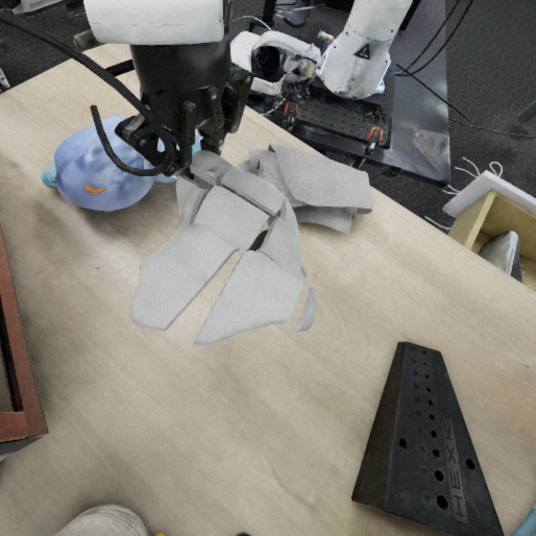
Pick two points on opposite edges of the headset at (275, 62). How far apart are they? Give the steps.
True span ≈ 14.7 cm
Edges: (275, 31), (275, 94)
Span in the image = 94 − 31 = 63 px
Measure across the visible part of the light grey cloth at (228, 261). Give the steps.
True span ≈ 13.1 cm
Edges: (171, 237), (300, 292)
Span in the image = √((300 − 171)² + (292 − 237)²) = 140 px
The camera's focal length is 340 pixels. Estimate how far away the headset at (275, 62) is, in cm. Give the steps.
Depth = focal length × true span / span in the image = 340 × 14.7 / 63 = 79.3 cm
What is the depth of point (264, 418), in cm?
41.1
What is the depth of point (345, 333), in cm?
47.4
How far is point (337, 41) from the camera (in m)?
0.791
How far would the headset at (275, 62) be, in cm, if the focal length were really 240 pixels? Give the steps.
Depth = focal length × true span / span in the image = 240 × 14.7 / 63 = 56.0 cm
